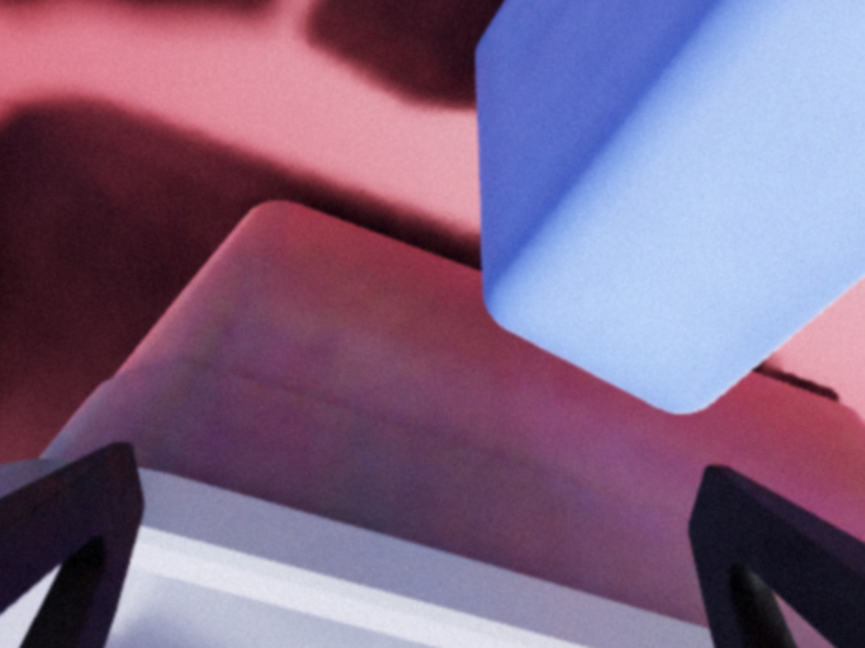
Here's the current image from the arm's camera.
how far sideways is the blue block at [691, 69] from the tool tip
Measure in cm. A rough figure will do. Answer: Estimate: 5 cm right.
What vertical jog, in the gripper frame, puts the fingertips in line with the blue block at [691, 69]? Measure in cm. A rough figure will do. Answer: It's 5 cm up in the gripper's frame.
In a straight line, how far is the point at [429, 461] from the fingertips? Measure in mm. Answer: I estimate 144 mm.
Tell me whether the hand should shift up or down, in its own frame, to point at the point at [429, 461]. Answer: Go down.
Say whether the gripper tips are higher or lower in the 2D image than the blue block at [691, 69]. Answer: The gripper tips are lower in the 2D image.
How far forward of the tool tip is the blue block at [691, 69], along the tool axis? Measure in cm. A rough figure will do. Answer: 7 cm forward.
